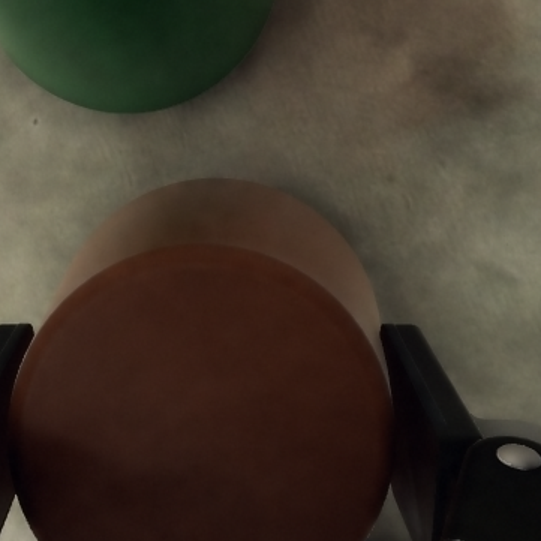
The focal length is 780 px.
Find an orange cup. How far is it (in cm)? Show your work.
Location: (236, 306)
Endpoints: (40, 322), (386, 495)
Span in the image = √((386 − 40)² + (495 − 322)²) = 387 px
Real span ≈ 5.2 cm
Distance from the camera = focal length × real span / span in the image = 780 × 5.2 / 387 = 10.5 cm
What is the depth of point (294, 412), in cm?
10.6
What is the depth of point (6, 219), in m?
0.206
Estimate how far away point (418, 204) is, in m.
0.203
